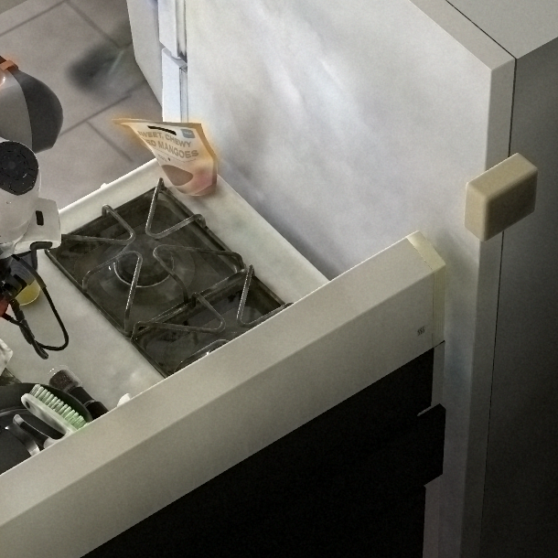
Depth estimate for the surface at (320, 364), please. Answer in metres. Round it.

Roughly 4.1 m

Depth reading at the grate at (70, 236) (metres)? Round it.

Roughly 4.5 m

Find the depth of the surface at (432, 274). Answer in metres. Round it.

Roughly 4.1 m

Compute the depth of the surface at (274, 525) in camera coordinates. Answer in metres. Round it.

Roughly 4.2 m

is the surface at (549, 218) further away than 10 m from cam

Nope

